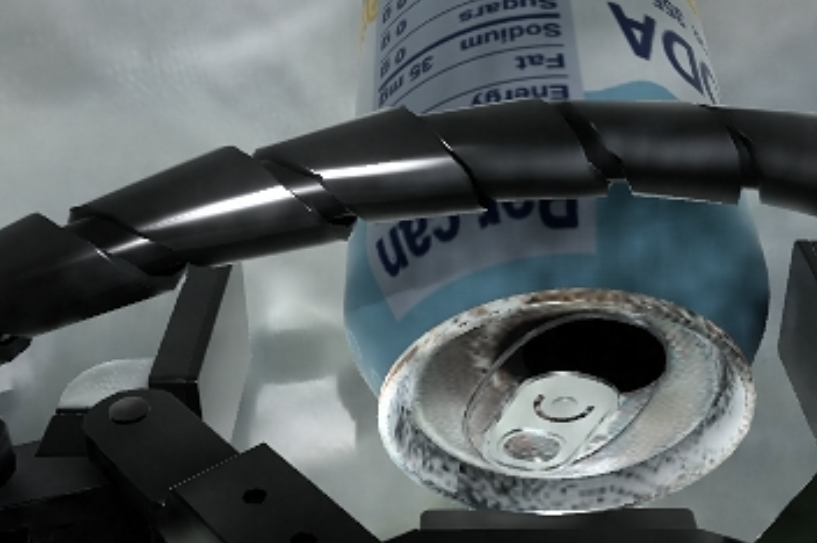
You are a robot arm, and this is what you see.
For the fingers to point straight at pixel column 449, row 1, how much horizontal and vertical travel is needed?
Jog 12 millimeters left and 40 millimeters up.
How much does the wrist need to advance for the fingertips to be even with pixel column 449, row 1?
I'd say 14 millimeters.
